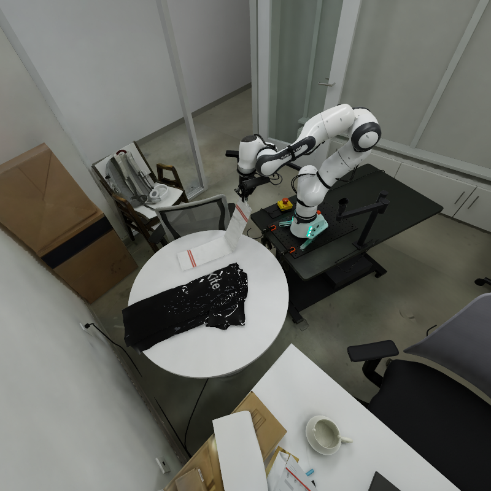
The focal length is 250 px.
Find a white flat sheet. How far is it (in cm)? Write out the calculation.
Location: (231, 447)
Endpoints: (218, 457), (260, 450)
Span in the image = √((260 − 218)² + (457 − 450)²) = 43 px
Physical span ≈ 15.0 cm
Depth = focal length × physical span ÷ span in the image = 250 × 15.0 ÷ 43 = 87.2 cm
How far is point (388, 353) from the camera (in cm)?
116.7
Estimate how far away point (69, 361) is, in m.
1.093
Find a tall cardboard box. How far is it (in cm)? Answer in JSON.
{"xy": [37, 216], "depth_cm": 168.6}
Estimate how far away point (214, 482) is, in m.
0.867
